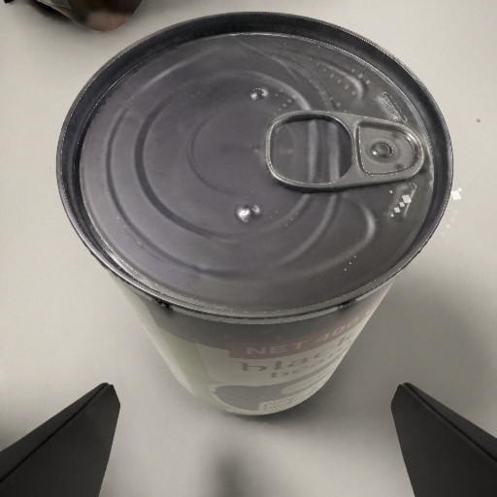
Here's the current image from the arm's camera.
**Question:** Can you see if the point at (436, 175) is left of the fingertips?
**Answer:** No.

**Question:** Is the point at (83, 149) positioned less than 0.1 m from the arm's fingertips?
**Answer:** Yes.

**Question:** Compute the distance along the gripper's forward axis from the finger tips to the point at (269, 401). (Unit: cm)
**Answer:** 0.7 cm.

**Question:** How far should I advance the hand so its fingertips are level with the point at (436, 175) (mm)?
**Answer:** 12 mm.

